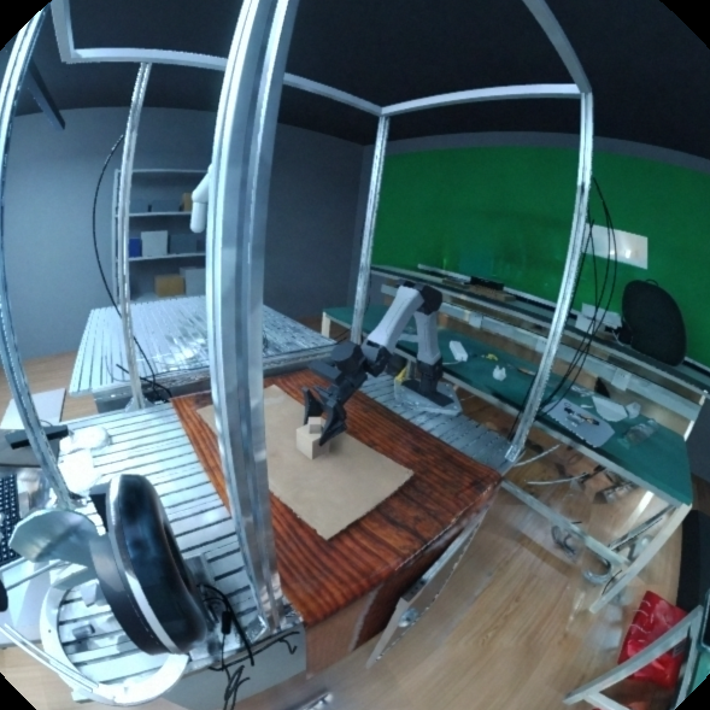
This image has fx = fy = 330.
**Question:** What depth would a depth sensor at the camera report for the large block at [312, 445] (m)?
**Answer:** 0.737 m.

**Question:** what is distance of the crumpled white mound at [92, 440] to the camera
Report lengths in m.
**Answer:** 0.635 m.

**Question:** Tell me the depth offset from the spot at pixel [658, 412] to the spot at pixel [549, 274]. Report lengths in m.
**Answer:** 0.434 m.

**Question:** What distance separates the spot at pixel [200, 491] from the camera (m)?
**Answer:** 0.606 m.

